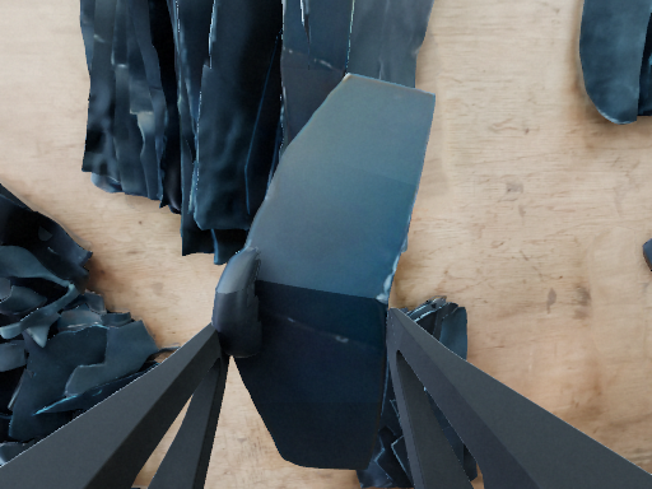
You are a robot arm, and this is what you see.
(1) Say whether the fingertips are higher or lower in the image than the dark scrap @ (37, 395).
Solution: higher
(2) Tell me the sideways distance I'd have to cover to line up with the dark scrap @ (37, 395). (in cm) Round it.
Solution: 21cm left
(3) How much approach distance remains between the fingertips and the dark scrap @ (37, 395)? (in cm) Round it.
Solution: 7cm
